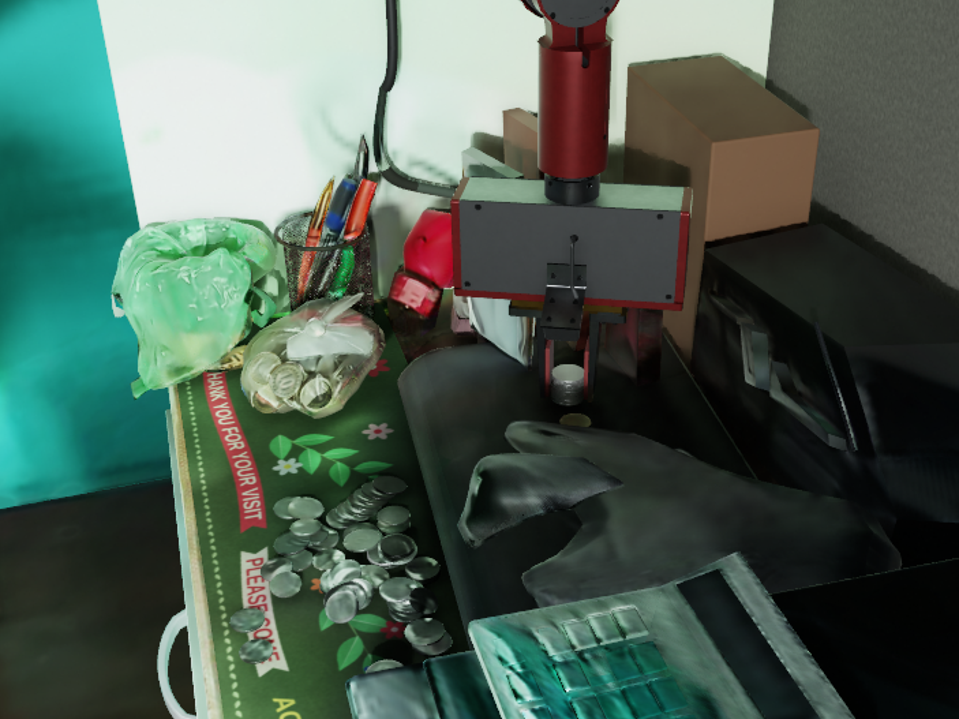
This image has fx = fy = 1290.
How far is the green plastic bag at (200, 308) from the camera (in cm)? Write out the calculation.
Real size ≈ 12.8 cm
Edge pixels: (180, 221), (213, 365)
Size in the image = √((213 - 180)² + (365 - 221)²) = 148 px
Distance = focal length · real size / size in the image = 1290 · 12.8 / 148 = 111.6 cm
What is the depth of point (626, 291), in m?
0.883
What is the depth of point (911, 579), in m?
0.574
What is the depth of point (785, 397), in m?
0.845
